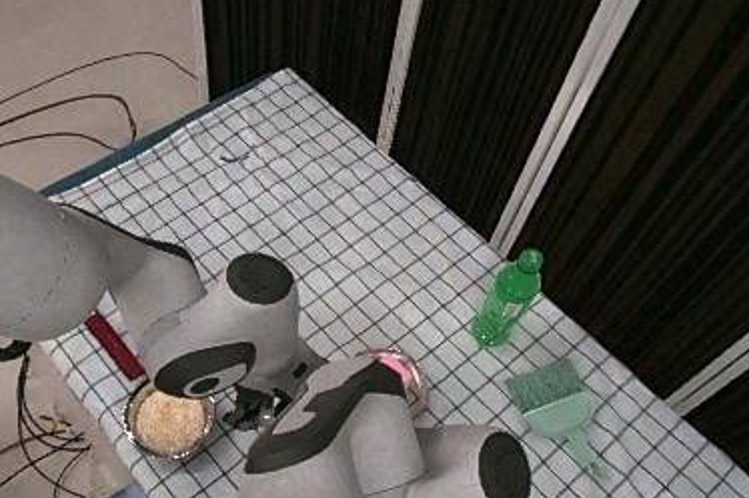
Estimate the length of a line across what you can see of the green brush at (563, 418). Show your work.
Physical size ~ 18.8 cm
Endpoints: (534, 370), (600, 479)
Size in the image = sqrt((600 - 534)**2 + (479 - 370)**2) = 127 px
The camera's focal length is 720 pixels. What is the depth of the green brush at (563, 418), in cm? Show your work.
Depth = focal length * physical size / size in the image = 720 * 18.8 / 127 = 106.6 cm
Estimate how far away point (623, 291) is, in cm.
141.3
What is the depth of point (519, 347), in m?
1.177
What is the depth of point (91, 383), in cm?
110.9
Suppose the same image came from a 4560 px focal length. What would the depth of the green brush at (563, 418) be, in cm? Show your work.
Depth = focal length * physical size / size in the image = 4560 * 18.8 / 127 = 675.0 cm
